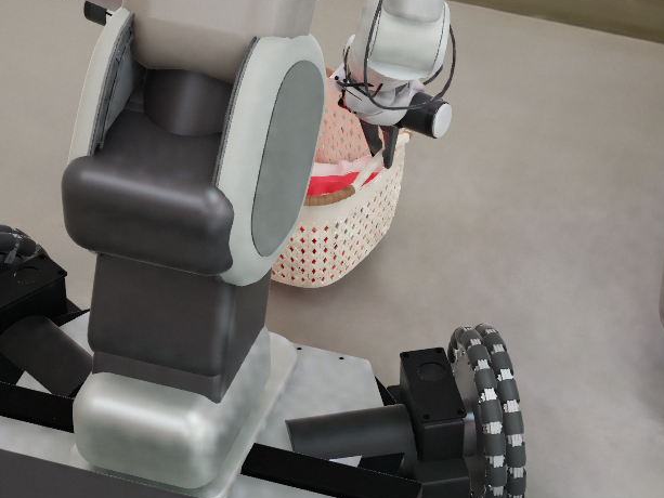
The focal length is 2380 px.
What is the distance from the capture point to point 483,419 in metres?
2.325

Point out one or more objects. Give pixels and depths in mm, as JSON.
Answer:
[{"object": "laundry basket", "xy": [391, 181], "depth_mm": 2688}]

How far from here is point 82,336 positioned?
248.1 cm

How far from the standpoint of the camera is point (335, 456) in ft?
7.691

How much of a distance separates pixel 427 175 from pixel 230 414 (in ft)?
2.337

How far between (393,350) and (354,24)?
2.138ft

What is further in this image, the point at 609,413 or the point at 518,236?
the point at 518,236

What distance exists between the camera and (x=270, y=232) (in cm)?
223.7

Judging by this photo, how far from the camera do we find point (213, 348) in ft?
7.354

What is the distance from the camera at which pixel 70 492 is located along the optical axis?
216.1 centimetres

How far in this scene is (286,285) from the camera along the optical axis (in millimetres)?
2753

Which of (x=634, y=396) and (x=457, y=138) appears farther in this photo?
(x=457, y=138)

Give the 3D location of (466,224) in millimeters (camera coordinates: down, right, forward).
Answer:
(-29, 160, 2839)

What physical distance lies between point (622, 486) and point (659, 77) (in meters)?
0.752

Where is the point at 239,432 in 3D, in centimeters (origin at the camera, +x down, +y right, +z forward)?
(18.2, -9.1, 235.5)

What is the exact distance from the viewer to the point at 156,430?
7.360ft

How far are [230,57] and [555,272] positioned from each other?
714mm
